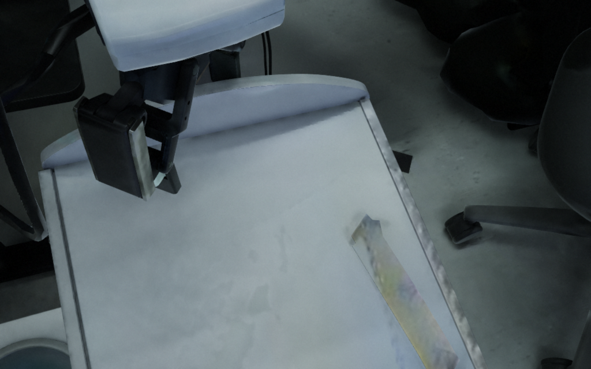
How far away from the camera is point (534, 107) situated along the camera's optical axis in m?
1.354

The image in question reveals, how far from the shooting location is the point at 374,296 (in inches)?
15.36

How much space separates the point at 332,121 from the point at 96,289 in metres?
0.213

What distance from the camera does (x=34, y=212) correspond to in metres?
0.184

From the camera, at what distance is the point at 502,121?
1431mm

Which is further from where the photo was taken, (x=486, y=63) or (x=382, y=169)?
(x=486, y=63)

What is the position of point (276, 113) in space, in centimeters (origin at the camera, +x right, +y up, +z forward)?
(-1.4, 5.4, 43.4)

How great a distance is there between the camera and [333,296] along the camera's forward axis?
387 mm

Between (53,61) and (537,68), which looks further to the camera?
(537,68)

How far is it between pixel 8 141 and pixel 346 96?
31.6 centimetres

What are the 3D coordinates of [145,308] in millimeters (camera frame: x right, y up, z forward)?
(-98, -81, 368)

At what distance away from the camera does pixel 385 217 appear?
0.417 meters

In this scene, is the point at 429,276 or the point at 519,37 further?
the point at 519,37

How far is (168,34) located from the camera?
0.599ft

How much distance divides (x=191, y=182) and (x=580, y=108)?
75.6 centimetres

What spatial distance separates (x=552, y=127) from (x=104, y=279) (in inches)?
30.37

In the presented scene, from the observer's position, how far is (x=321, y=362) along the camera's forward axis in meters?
0.367

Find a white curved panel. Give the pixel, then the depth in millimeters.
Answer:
[217, 98], 389 millimeters
